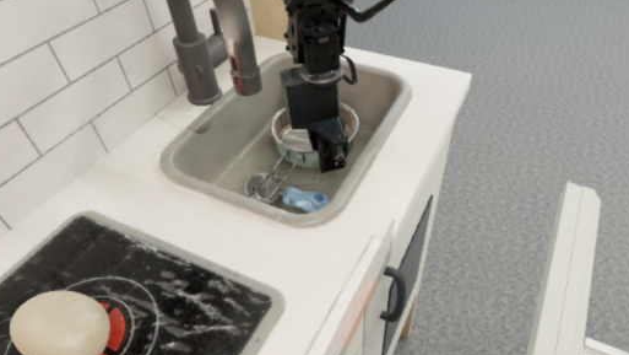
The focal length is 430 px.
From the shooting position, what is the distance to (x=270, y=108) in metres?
0.533

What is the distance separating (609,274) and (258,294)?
103.5 cm

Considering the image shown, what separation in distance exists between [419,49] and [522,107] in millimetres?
519

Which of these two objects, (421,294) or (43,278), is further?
(421,294)

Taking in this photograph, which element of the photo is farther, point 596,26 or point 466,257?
point 596,26

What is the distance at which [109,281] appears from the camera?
1.015ft

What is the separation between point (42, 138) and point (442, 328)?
839mm

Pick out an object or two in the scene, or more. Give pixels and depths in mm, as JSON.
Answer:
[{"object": "silver pot", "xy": [296, 139], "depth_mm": 513}, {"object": "potato", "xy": [50, 319], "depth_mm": 249}]

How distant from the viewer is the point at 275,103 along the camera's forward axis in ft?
1.772

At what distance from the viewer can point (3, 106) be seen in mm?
326

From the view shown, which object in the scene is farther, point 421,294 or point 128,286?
point 421,294

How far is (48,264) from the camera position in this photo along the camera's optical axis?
324mm

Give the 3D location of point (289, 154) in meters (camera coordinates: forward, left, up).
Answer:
(0.469, 0.026, 0.025)

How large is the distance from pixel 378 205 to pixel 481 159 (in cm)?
106.5

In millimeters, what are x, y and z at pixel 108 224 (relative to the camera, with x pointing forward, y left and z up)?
(348, 160, -37)

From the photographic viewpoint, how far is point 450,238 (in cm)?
109.8

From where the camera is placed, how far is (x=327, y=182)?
461mm

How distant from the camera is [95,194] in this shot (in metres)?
0.378
